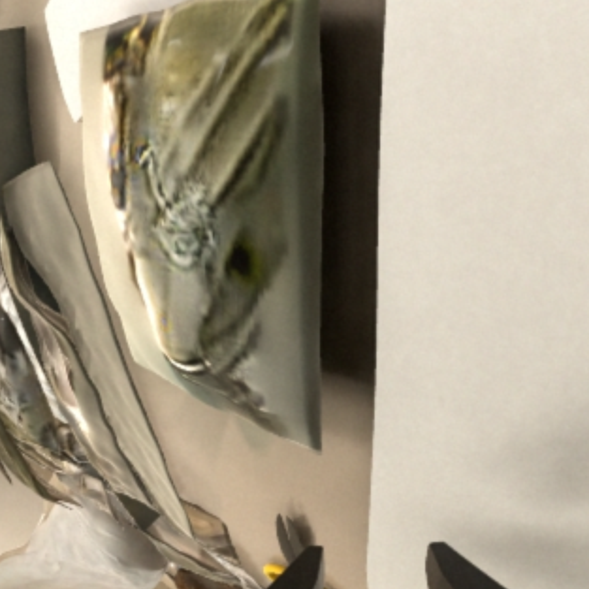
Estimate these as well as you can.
Give the lateral move that would center the gripper on the green white packet at <172, 207>. Answer in mm.
left 44 mm
Give the lateral move that would center the gripper on the spot at pixel <413, 452>. Answer in mm.
right 10 mm
What is the remaining forward travel for the fingers to reach the green white packet at <172, 207> (mm)?
7 mm
As viewed from the wrist camera, by how much is the green white packet at <172, 207> above or below the gripper's line (mm)?
up 85 mm
How far forward of the tool tip is the spot at pixel <413, 452>, along the tool axis (mm)?
16 mm
